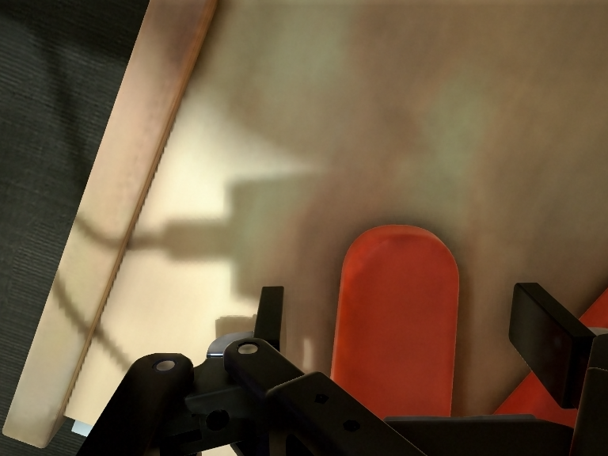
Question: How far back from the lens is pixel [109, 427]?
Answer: 9.0 centimetres

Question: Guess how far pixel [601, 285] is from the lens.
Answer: 17.6 centimetres

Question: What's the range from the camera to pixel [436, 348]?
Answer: 16.1 centimetres

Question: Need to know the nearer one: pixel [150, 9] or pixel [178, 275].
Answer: pixel [150, 9]

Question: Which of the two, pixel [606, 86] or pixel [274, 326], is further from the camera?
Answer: pixel [606, 86]

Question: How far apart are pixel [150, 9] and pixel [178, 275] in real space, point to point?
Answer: 8.8 centimetres

